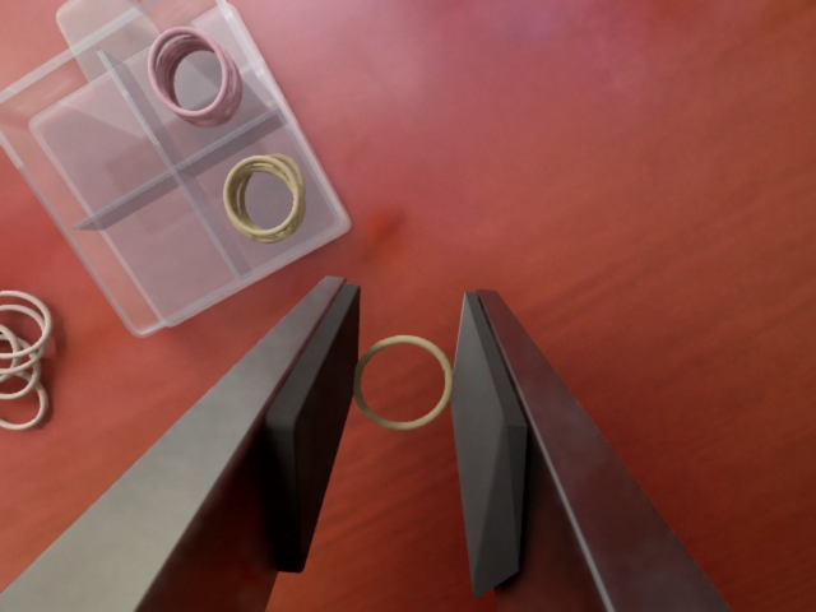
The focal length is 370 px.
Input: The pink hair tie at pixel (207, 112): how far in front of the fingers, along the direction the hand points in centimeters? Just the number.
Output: 3.5
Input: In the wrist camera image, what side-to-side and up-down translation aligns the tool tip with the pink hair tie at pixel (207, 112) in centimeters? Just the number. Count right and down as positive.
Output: -5.2, -4.5
